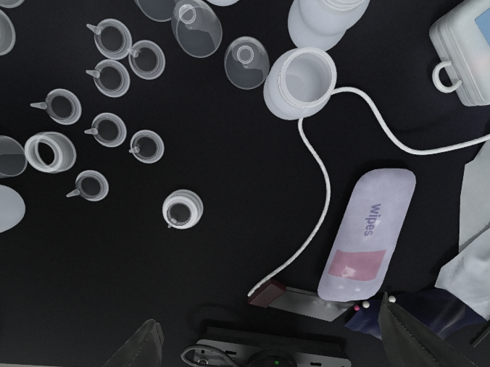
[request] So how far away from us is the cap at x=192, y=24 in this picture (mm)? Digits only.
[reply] 207
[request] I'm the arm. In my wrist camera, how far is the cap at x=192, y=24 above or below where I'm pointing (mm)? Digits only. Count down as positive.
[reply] -114
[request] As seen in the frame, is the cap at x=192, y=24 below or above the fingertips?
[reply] above
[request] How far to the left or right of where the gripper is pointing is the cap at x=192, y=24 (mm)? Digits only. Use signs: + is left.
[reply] 56
